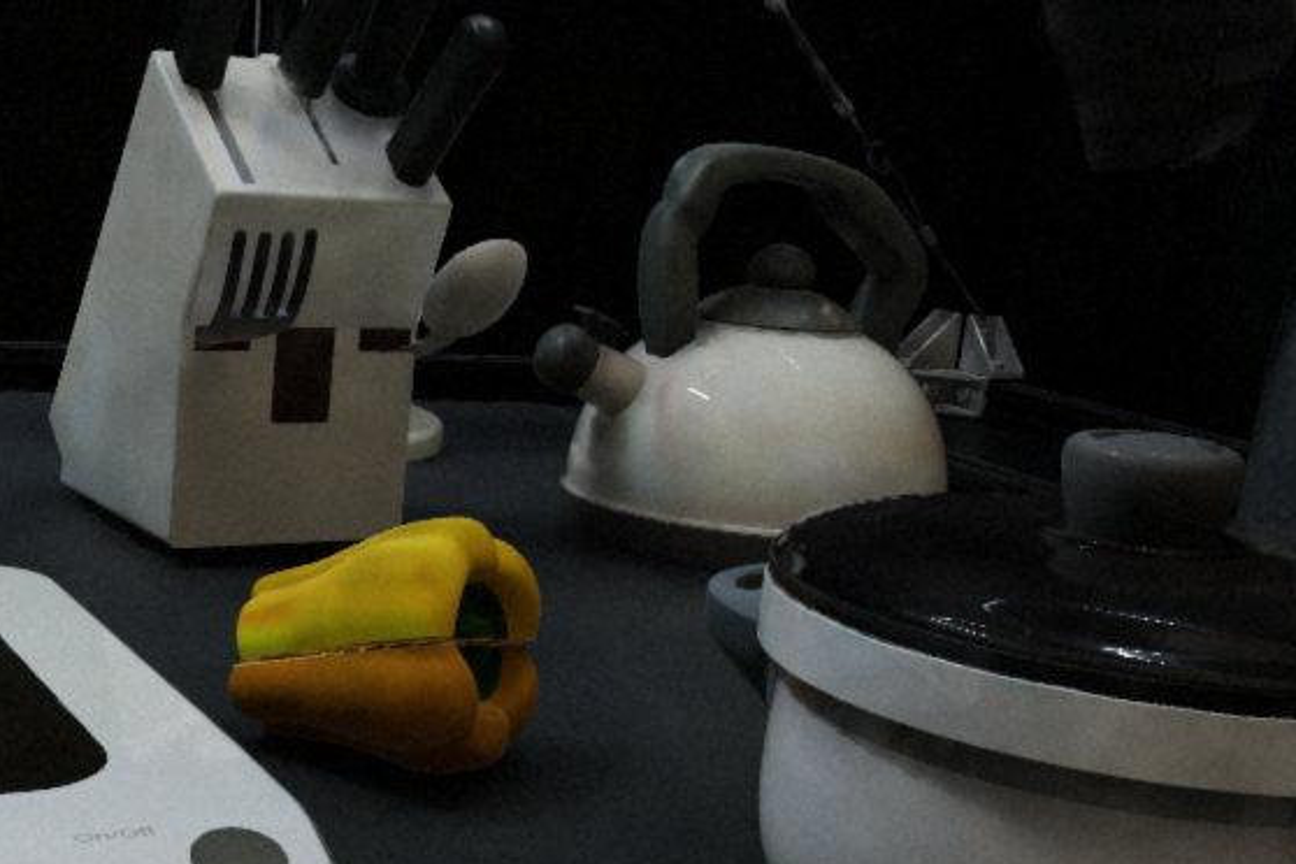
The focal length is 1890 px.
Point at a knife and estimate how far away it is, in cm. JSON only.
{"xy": [449, 101], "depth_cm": 49.0}
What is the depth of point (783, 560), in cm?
30.4
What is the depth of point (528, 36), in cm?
85.4
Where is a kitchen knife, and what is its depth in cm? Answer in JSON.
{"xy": [310, 56], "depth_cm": 50.7}
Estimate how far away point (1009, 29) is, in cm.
90.4
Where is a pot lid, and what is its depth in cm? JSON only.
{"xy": [1141, 528], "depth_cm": 29.0}
